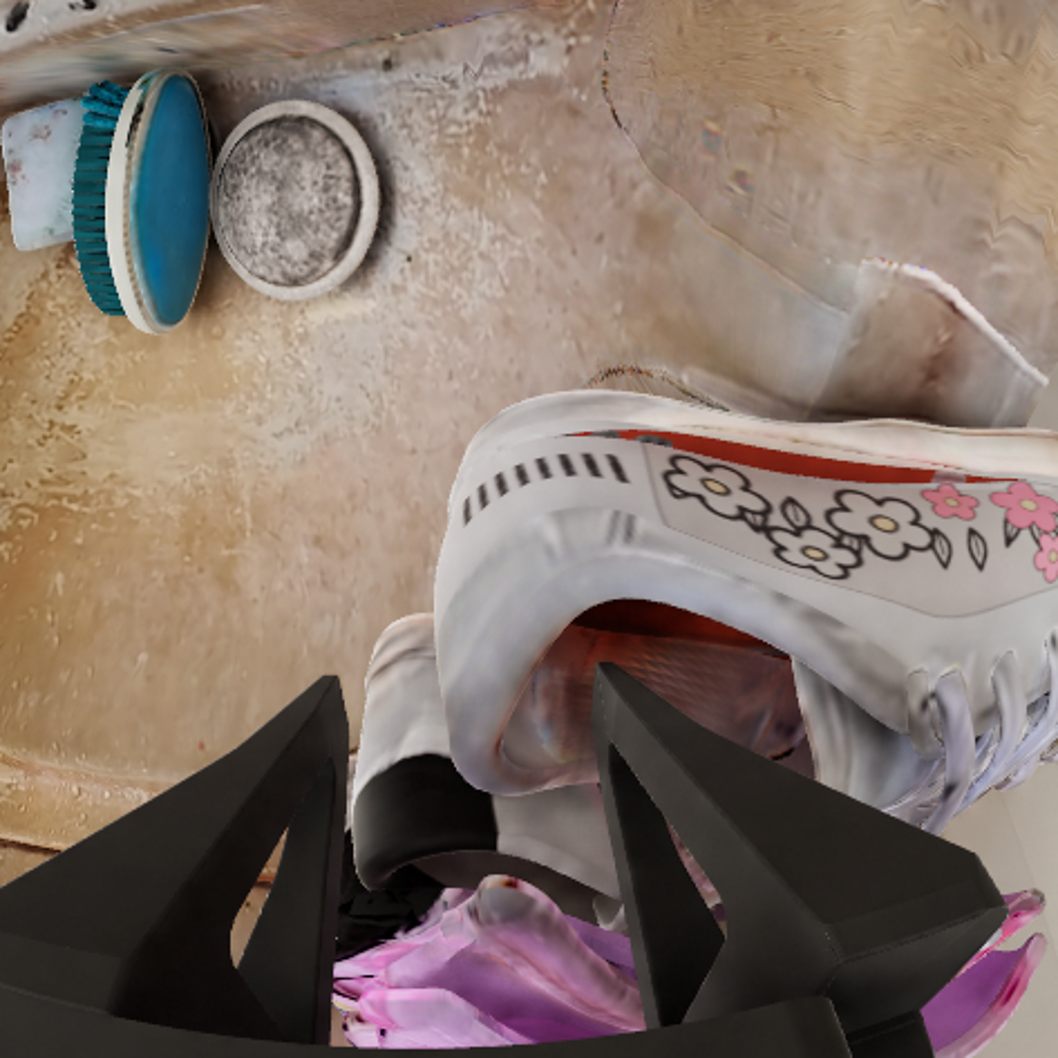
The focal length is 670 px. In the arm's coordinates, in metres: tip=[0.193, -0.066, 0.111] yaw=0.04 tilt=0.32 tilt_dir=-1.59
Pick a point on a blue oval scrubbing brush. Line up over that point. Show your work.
Blue oval scrubbing brush: at (159, 124)
Spot straight below the gripper: (465, 520)
Gap right in the image ≈ -0.134 m
Gap up in the image ≈ 0.066 m
Image right, in the arm's axes = (cos(yaw), sin(yaw)) = (cos(0.04), sin(0.04)) = (0.999, 0.040)
Image up, in the arm's axes = (-sin(yaw), cos(yaw)) = (-0.040, 0.999)
Move = gap right * image right + gap up * image up = -0.134 * (0.999, 0.040) + 0.066 * (-0.040, 0.999) = (-0.137, 0.061) m
Goal = tip + move = (0.193, -0.066) + (-0.137, 0.061) = (0.056, -0.005) m
Length of the move = sqrt((-0.137)^2 + 0.061^2) = 0.150 m
Lined up to begin with (within 0.02 m)? 0.150 >= 0.02, so no
